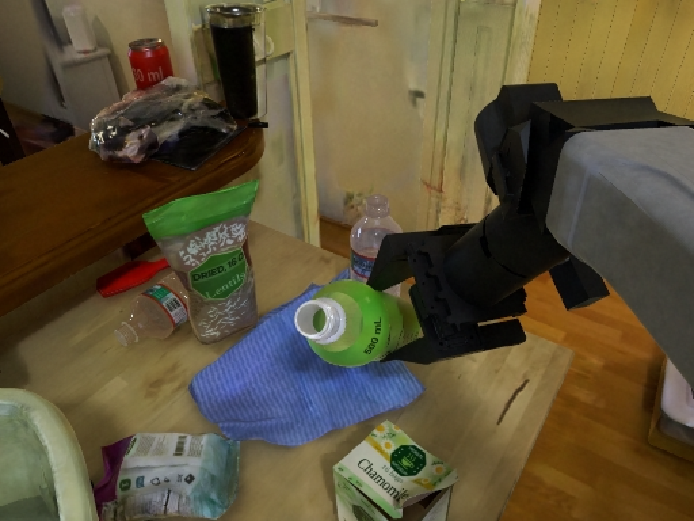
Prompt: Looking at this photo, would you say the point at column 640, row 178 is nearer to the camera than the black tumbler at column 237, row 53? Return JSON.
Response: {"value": true}

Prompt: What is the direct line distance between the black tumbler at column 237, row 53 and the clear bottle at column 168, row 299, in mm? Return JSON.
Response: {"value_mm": 408}

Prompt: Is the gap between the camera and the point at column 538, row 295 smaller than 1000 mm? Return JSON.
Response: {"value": false}

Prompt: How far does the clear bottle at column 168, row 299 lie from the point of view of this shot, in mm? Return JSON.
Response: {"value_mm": 686}

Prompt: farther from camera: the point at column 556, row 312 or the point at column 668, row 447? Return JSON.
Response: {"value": "point at column 556, row 312"}

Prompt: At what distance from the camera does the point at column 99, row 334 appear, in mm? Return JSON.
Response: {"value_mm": 717}

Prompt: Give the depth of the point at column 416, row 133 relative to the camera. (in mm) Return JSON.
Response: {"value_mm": 2007}

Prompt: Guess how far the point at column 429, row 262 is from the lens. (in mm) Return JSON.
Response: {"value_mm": 412}

